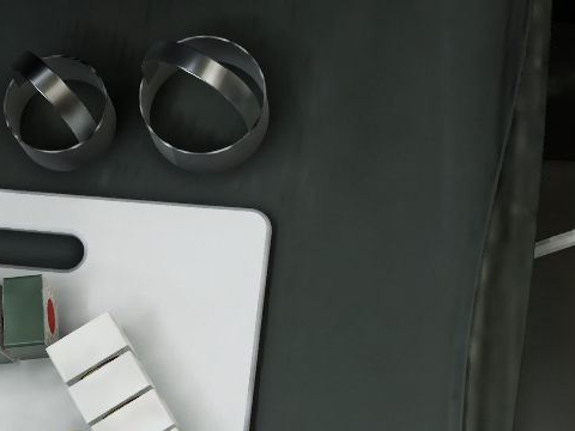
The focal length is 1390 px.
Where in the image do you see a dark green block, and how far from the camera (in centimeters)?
[25, 316], 70.5 centimeters

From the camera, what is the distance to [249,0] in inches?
31.46

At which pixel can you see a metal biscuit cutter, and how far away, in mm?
(180,54), 704 mm

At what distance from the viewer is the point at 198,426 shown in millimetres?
722

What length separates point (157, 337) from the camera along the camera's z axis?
737mm

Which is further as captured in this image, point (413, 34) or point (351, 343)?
point (413, 34)

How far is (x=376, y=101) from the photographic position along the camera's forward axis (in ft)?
2.55

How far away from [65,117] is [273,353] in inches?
6.50

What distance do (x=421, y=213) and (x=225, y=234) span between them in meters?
0.11

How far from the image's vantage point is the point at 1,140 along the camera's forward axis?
2.565 feet

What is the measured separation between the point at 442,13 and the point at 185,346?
0.24 m

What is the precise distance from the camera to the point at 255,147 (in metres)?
0.77

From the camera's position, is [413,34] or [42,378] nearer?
[42,378]

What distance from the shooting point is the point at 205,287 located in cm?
74.3

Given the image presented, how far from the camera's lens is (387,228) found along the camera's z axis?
756mm

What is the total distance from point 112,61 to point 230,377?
197mm

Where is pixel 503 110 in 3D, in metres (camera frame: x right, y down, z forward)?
(0.120, -0.058, 0.773)

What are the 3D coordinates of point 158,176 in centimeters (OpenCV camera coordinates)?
(-7.1, -2.2, 77.1)
